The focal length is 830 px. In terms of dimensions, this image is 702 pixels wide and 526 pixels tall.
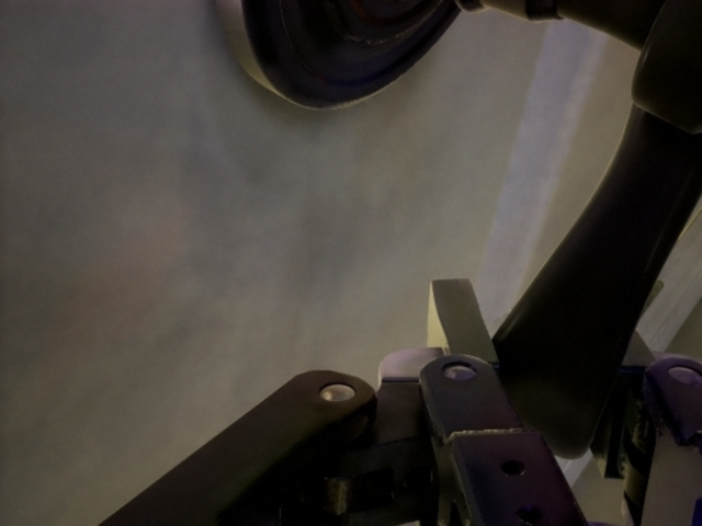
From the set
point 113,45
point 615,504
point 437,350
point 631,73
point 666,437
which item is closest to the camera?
point 113,45

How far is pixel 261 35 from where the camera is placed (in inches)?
3.93

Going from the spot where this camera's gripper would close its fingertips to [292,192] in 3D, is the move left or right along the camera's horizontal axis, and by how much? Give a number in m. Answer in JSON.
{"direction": "left", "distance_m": 0.043}

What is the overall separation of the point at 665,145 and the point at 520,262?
0.23m

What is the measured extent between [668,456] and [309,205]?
0.07m

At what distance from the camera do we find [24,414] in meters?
0.11

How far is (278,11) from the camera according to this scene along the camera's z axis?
0.10m

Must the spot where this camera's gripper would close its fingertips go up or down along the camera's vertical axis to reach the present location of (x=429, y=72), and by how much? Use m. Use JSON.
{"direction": "up", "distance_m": 0.049}

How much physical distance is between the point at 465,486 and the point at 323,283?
8.6 centimetres

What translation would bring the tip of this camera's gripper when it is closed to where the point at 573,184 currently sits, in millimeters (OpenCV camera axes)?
(54, -44, 157)

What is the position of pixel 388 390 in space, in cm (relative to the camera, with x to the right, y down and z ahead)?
(0.6, 2.0, 12.9)

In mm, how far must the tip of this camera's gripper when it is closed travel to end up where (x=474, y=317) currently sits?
24

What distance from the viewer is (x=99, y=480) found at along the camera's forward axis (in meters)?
0.14

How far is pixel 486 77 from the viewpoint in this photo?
0.18 meters

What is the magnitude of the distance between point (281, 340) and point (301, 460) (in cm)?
6.9

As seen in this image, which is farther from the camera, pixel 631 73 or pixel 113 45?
pixel 631 73

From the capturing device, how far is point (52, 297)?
104mm

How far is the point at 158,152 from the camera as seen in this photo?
10.5 centimetres

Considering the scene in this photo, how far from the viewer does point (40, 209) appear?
0.308 feet

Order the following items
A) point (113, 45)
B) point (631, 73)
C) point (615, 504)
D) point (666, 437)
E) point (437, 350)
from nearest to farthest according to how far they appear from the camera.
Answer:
point (113, 45), point (666, 437), point (437, 350), point (631, 73), point (615, 504)

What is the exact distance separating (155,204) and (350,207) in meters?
0.06

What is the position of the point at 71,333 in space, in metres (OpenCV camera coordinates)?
(-0.037, 0.009, 0.111)

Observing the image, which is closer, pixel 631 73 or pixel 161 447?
pixel 161 447

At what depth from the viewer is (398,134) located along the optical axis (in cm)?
16.3

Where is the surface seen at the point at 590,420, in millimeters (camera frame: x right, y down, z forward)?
(40, 26, 139)

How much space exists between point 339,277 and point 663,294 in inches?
36.60
